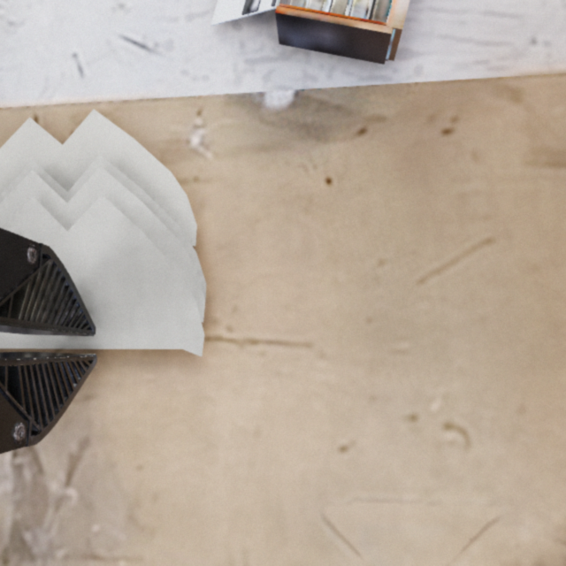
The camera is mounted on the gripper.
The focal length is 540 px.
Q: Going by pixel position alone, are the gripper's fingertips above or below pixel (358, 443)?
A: Above
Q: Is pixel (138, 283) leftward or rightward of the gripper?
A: Right
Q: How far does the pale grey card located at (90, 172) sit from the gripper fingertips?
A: Approximately 2.6 inches
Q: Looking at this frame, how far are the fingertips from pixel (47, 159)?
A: Approximately 3.0 inches
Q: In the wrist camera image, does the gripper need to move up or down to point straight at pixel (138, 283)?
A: Up
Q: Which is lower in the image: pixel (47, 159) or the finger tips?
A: The finger tips
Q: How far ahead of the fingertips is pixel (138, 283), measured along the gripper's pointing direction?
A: Approximately 0.2 inches
